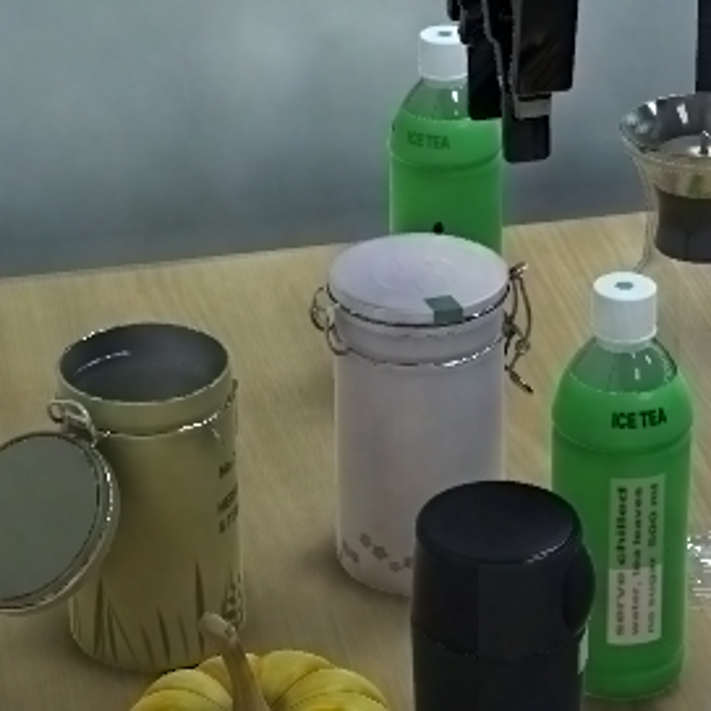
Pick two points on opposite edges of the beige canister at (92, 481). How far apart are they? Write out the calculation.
Actual size ~ 16.3 cm
Opposite edges: (88, 335), (99, 660)
Apparent size = sqrt((99 - 88)**2 + (660 - 335)**2) = 325 px
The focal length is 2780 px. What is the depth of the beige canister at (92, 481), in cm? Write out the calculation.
Depth = focal length * actual size / apparent size = 2780 * 16.3 / 325 = 139.4 cm
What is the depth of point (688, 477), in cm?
132.0
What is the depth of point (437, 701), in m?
1.081
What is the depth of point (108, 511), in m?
1.309
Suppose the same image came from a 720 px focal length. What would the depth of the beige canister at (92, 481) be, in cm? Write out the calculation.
Depth = focal length * actual size / apparent size = 720 * 16.3 / 325 = 36.1 cm
